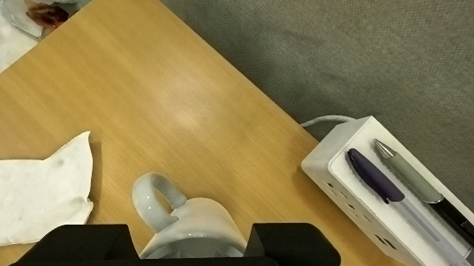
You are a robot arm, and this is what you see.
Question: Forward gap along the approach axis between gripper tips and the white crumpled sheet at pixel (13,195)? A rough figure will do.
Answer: 7 centimetres

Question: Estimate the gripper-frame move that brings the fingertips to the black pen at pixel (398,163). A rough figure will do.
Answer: right by 17 centimetres, up by 7 centimetres, forward by 1 centimetre

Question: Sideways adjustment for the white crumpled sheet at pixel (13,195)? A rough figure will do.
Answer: left by 21 centimetres

